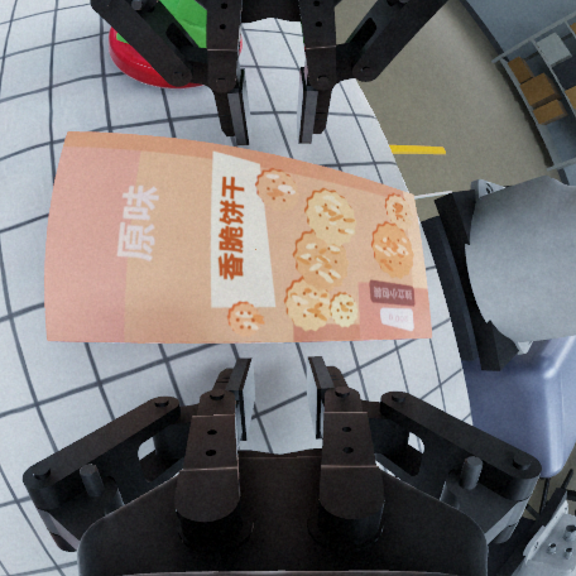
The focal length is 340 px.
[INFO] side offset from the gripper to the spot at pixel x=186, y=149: left 0.043 metres
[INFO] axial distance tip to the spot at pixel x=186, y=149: 0.013 metres
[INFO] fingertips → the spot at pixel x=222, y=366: 0.046 metres
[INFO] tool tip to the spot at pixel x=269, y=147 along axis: 0.089 metres
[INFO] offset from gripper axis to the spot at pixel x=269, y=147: left 0.007 metres and up 0.126 metres
